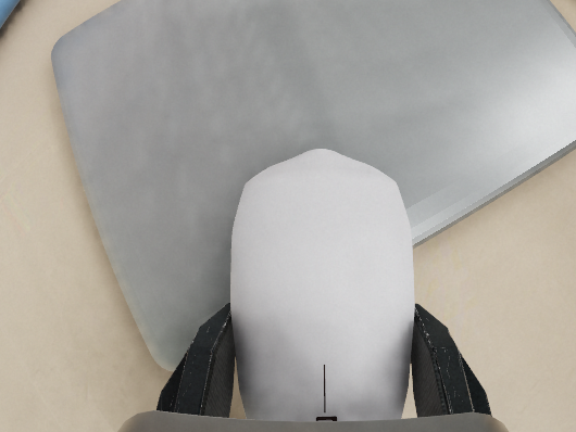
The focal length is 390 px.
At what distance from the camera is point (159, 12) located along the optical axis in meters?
0.209

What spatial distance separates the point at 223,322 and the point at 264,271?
0.021 metres

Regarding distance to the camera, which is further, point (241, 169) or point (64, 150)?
point (64, 150)

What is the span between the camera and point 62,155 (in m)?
0.215

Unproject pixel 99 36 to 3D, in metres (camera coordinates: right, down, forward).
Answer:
(-0.119, -0.112, 0.209)

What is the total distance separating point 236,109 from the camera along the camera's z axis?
0.191 m

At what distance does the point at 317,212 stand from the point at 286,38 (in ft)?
0.402

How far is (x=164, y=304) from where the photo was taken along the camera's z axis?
0.572 feet

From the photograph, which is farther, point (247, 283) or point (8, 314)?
point (8, 314)

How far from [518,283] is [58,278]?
10.17 inches

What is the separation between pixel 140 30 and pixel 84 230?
0.397ft

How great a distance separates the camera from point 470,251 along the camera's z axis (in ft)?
0.620

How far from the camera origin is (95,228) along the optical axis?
204mm

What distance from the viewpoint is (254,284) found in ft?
0.395

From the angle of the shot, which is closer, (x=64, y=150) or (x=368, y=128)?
(x=368, y=128)

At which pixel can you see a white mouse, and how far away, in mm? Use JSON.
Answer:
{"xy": [327, 263], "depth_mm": 117}

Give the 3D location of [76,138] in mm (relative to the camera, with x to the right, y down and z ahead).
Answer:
(-119, -44, 196)

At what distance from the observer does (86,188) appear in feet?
0.628
